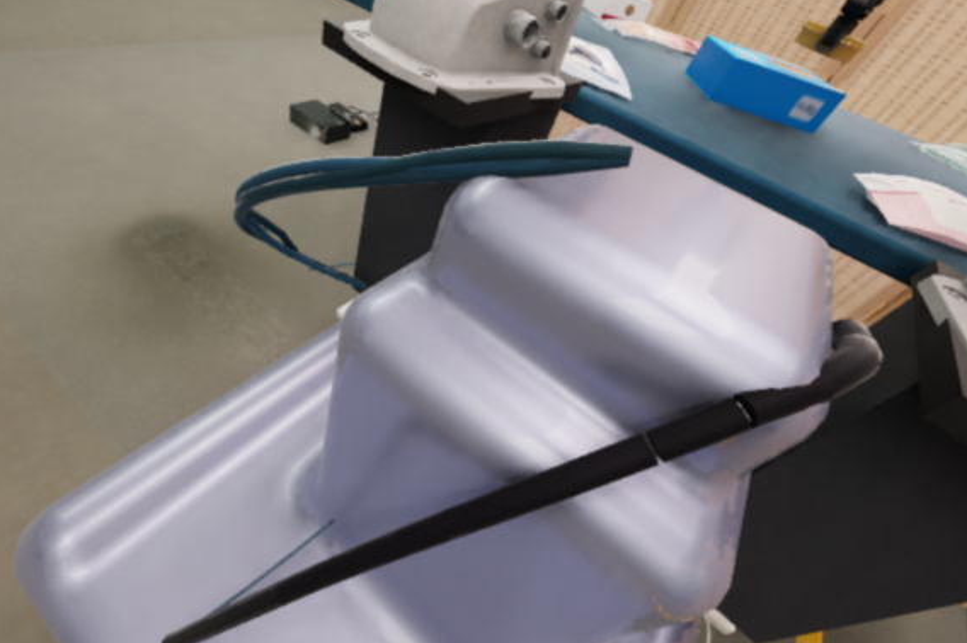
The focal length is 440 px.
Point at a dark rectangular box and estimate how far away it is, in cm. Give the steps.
Location: (314, 111)
Endpoints: (293, 103), (346, 139)
Size in pixels = √((346 − 293)² + (139 − 103)²) = 64 px
Actual size ≈ 25.0 cm
Distance from the camera = focal length × actual size / size in pixels = 440 × 25.0 / 64 = 171.9 cm
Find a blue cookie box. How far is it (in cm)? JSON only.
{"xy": [812, 106], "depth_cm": 61.0}
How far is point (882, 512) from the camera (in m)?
0.33
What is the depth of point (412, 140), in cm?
47.3
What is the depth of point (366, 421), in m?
0.29
